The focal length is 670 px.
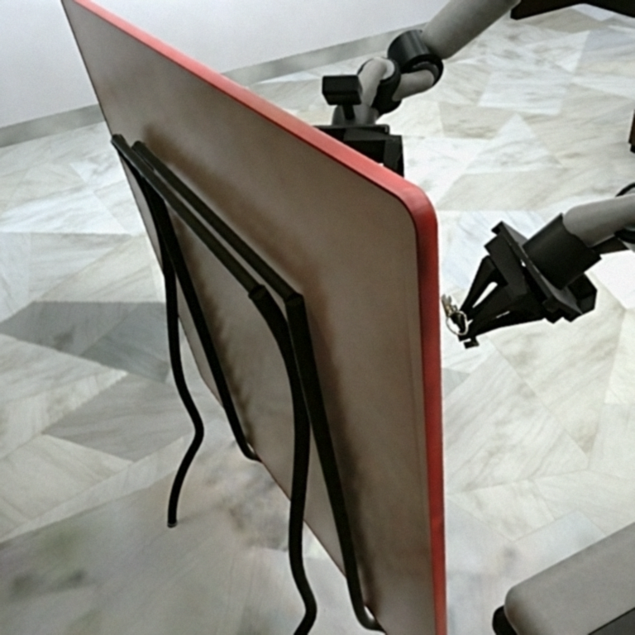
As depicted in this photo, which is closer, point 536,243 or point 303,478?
point 536,243

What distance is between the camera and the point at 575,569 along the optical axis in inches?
47.18

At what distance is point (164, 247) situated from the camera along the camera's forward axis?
3.870ft

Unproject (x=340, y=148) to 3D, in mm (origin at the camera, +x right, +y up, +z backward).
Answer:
(17, 123, -489)

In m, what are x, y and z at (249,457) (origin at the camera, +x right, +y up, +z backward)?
(-0.153, -0.314, -1.498)

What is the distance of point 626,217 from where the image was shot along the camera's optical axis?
55.4 cm

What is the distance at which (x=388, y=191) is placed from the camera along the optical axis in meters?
0.437

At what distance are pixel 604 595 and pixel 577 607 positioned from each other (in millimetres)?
55

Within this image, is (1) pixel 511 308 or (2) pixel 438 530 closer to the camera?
(1) pixel 511 308

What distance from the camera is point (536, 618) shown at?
114.1 cm

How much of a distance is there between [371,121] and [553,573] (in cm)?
86.6

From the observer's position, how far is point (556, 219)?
0.613 metres

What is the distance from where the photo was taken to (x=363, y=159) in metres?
0.471

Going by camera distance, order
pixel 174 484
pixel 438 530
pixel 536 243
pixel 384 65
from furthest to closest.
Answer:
pixel 174 484, pixel 384 65, pixel 438 530, pixel 536 243

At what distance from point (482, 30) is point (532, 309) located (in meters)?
0.412

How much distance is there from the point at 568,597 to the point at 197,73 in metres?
1.041

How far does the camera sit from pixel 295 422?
33.35 inches
